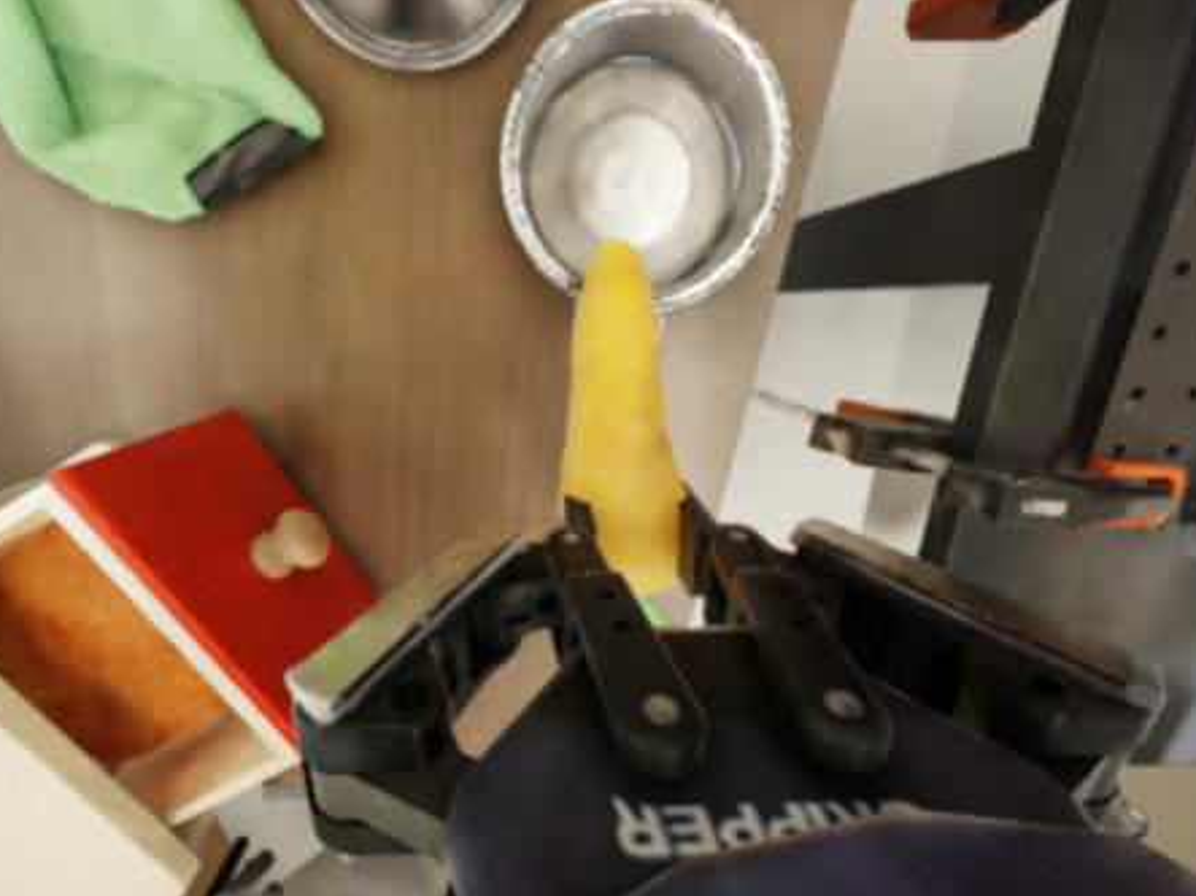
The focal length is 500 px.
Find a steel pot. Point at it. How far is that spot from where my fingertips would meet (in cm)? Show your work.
Where the fingertips would meet: at (623, 507), depth ≈ 17.0 cm
Steel pot: at (608, 95), depth ≈ 19.3 cm
Forward = object depth - fingertip depth = 19.3 - 17.0 = 2.3 cm
Right of the fingertips ≈ -0.1 cm
Down from the fingertips ≈ -15.6 cm
Distance = √(forward² + right² + down²) = √(2.3² + (-0.1)² + (-15.6)²) = 15.8 cm
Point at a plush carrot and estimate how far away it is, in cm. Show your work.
Position in the image: (614, 365)
Edge pixels: (570, 426), (669, 434)
Size in the image = √((669 - 570)² + (434 - 426)²) = 99 px
Physical size ≈ 3.0 cm
Distance = focal length · physical size / size in the image = 500 · 3.0 / 99 = 15.2 cm
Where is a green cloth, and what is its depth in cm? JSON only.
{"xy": [28, 6], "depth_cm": 17.4}
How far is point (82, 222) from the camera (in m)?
0.204
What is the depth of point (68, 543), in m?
0.166
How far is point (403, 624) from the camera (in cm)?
8.6
